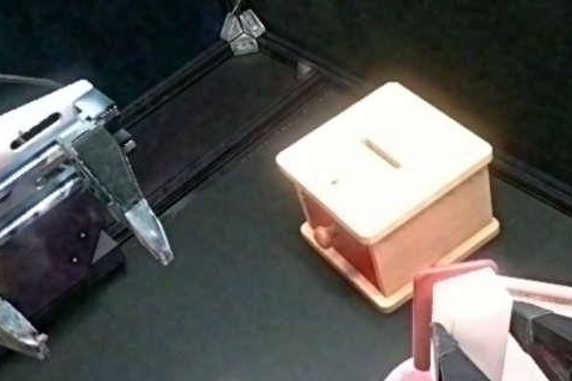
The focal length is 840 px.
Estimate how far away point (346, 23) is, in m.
0.95
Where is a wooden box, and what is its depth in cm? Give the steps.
Location: (351, 180)
Edges: (314, 248), (472, 133)
Size in the image = √((472 - 314)² + (248 - 133)²) = 195 px
Physical size ≈ 17.9 cm
Depth = focal length × physical size / size in the image = 840 × 17.9 / 195 = 77.1 cm
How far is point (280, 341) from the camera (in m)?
0.80
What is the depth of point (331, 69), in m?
1.02
